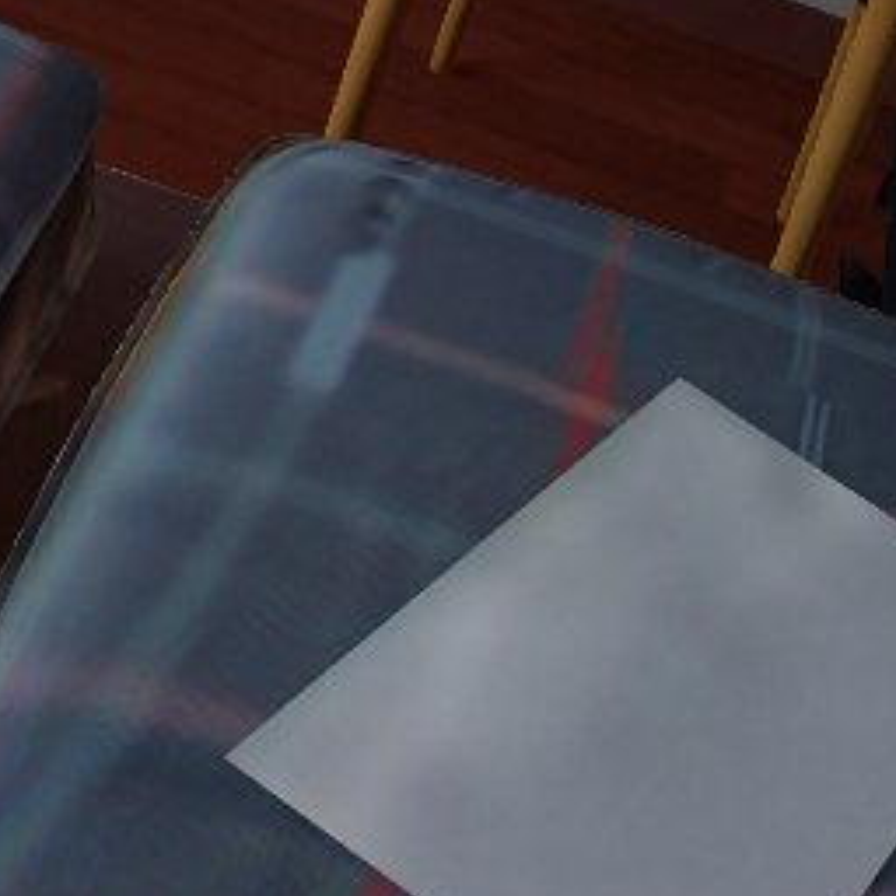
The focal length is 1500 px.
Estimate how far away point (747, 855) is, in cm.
57.3
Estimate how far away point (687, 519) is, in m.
0.67
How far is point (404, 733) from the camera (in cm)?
56.1
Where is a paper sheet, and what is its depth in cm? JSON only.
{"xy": [537, 785], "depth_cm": 56.4}
